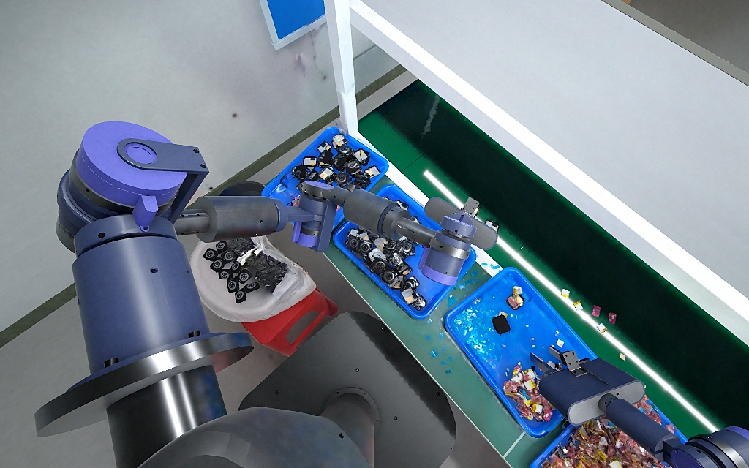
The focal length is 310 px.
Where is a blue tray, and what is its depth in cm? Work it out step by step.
Location: (492, 358)
Edge pixels: (487, 381), (564, 320)
Apparent size = √((564 − 487)² + (381 − 320)²) = 98 px
True size ≈ 25.4 cm
Depth = focal length × true size ÷ apparent size = 310 × 25.4 ÷ 98 = 80.3 cm
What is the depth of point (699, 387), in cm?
76.1
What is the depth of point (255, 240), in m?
1.012
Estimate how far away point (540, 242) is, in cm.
89.4
